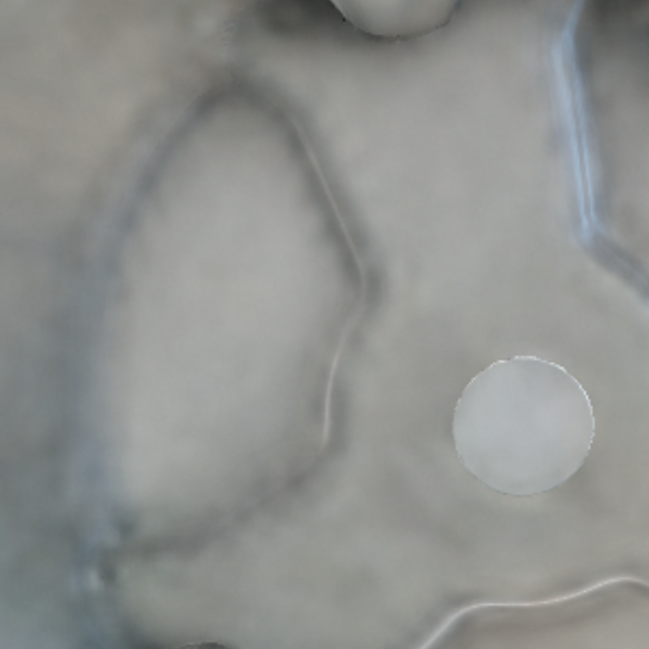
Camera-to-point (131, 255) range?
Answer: 137 mm.
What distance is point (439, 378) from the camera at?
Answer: 105 mm.
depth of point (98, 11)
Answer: 93 mm.
